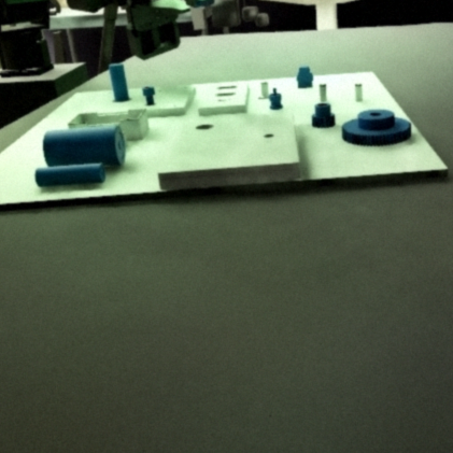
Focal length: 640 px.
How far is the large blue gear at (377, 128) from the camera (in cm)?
56.5
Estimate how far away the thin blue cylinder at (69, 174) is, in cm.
46.9
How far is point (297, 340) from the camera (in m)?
0.302
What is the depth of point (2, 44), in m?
0.986
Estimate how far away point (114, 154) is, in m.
0.517
